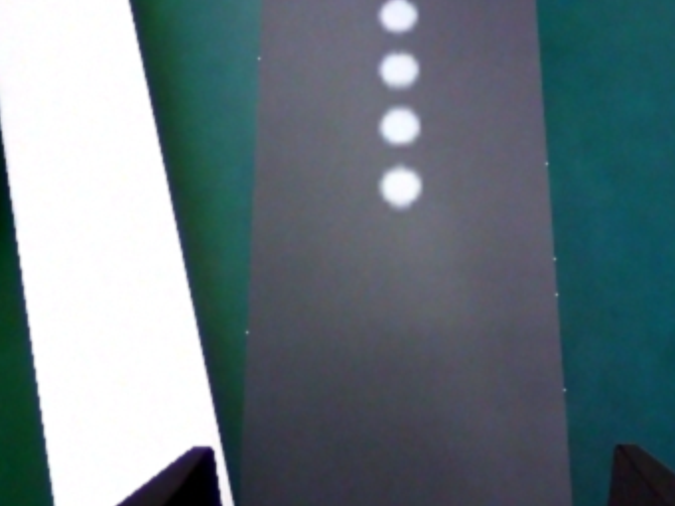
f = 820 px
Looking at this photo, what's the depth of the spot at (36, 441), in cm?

Looks like 20.7 centimetres.

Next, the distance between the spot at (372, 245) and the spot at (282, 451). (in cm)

About 2.5 centimetres, straight-line.

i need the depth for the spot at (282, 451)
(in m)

Somewhere near 0.089 metres.

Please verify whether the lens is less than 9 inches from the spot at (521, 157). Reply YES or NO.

YES

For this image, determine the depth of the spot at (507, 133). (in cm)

9.7 centimetres from the camera.

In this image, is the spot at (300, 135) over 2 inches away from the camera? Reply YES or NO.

YES

